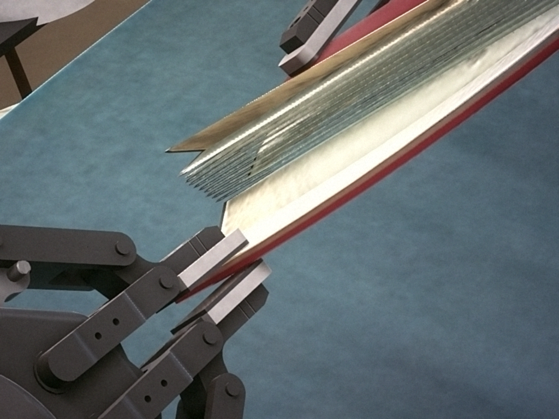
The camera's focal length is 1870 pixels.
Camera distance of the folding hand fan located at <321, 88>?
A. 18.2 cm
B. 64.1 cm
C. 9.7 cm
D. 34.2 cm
B. 64.1 cm
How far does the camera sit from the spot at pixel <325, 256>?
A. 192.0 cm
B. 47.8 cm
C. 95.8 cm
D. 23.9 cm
C. 95.8 cm
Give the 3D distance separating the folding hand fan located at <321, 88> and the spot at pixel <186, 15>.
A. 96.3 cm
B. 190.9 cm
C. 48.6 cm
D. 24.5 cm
C. 48.6 cm
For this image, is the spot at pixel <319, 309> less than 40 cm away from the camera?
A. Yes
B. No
B. No
